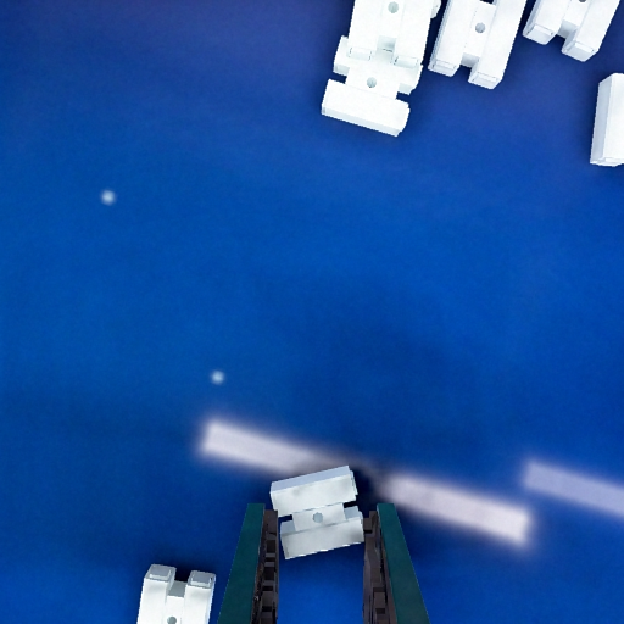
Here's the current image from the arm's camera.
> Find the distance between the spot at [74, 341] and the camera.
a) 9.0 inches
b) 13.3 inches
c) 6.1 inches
c) 6.1 inches
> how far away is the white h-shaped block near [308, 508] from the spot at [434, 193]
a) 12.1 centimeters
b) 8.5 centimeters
b) 8.5 centimeters
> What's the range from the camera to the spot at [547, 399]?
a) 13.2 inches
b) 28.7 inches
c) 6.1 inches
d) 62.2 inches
c) 6.1 inches
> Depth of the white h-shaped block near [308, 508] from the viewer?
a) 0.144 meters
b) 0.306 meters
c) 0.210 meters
a) 0.144 meters
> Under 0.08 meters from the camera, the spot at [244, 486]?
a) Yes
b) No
b) No
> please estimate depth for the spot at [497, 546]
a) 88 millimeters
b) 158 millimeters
b) 158 millimeters
